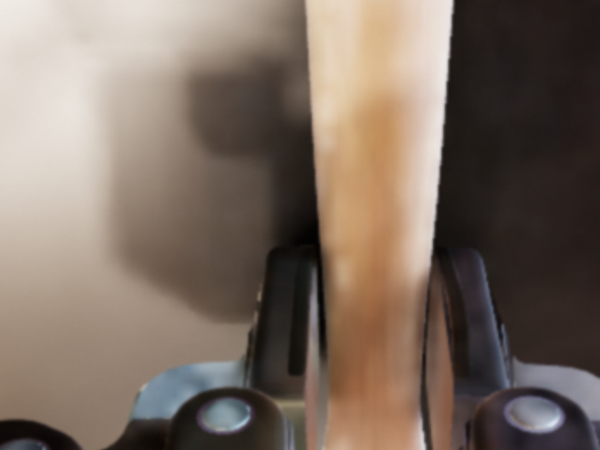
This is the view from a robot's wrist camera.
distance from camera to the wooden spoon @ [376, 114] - 127 mm.
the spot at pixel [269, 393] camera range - 111 mm.
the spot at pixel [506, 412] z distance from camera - 102 mm.
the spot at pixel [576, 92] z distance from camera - 134 mm.
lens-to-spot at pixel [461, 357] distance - 115 mm.
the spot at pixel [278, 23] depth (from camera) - 132 mm.
